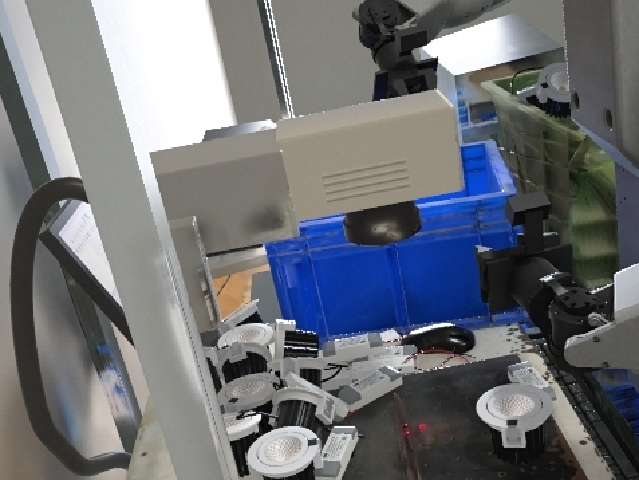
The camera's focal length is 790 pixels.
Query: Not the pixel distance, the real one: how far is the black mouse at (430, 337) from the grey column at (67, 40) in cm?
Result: 72.6cm
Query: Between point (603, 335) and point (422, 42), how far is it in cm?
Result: 56.7cm
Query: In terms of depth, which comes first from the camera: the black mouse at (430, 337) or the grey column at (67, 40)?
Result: the grey column
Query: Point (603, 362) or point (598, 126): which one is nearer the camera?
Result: point (603, 362)
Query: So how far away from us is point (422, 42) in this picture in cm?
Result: 115.2cm
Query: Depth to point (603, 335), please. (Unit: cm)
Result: 74.6cm
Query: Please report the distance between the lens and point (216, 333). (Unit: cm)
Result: 137.3cm
